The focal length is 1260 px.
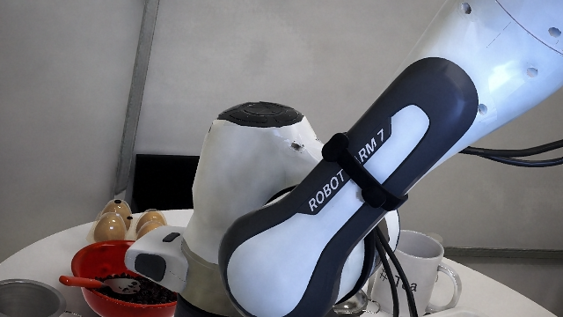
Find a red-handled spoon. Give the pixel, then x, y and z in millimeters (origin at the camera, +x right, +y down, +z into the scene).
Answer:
[68, 281], at (-247, 142, 1457)

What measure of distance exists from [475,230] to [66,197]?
783 mm

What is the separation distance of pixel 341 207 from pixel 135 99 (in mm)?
1149

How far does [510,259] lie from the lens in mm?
2453

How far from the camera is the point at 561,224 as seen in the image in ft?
8.01

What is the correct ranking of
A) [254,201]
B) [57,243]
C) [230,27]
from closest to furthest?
[254,201] < [57,243] < [230,27]

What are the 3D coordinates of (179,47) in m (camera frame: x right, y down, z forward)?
(-0.164, -0.176, 2.013)

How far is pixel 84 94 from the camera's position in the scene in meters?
2.01

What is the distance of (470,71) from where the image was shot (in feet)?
2.89

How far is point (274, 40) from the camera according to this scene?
206.3 cm

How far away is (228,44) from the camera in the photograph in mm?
2039

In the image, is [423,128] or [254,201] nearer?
[423,128]

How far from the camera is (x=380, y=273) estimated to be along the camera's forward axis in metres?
1.74

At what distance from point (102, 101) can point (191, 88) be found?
145mm

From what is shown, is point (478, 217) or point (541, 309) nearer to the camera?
point (541, 309)

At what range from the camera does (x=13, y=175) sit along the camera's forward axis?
2.03 m

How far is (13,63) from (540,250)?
109.2cm

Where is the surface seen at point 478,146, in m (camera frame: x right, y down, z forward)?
(0.358, -0.022, 2.294)
